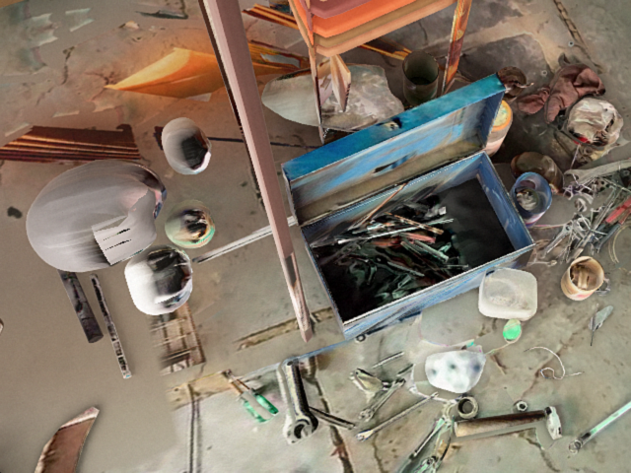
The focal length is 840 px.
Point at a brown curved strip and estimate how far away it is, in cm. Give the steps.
Position in the image: (64, 441)
Edges: (53, 435), (82, 446)
Size in the image = √((82 − 53)² + (446 − 435)²) = 31 px
True size ≈ 8.2 cm
Depth = focal length × true size ÷ size in the image = 840 × 8.2 ÷ 31 = 222.2 cm
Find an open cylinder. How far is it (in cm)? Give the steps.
Position in the image: (575, 294)
Edges: (565, 294), (598, 262)
Size in the image = √((598 − 565)² + (294 − 262)²) = 46 px
True size ≈ 12.0 cm
Depth = focal length × true size ÷ size in the image = 840 × 12.0 ÷ 46 = 219.1 cm
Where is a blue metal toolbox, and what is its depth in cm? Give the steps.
Position in the image: (352, 174)
Edges: (288, 196), (499, 106)
Size in the image = √((499 − 288)² + (196 − 106)²) = 229 px
True size ≈ 55.1 cm
Depth = focal length × true size ÷ size in the image = 840 × 55.1 ÷ 229 = 202.1 cm
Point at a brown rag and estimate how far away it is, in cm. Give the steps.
Position in the image: (577, 81)
Edges: (525, 112), (596, 74)
Size in the image = √((596 − 525)² + (112 − 74)²) = 81 px
True size ≈ 23.5 cm
Depth = focal length × true size ÷ size in the image = 840 × 23.5 ÷ 81 = 243.7 cm
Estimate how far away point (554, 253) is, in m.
2.25
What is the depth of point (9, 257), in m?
2.33
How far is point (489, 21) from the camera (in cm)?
248.0
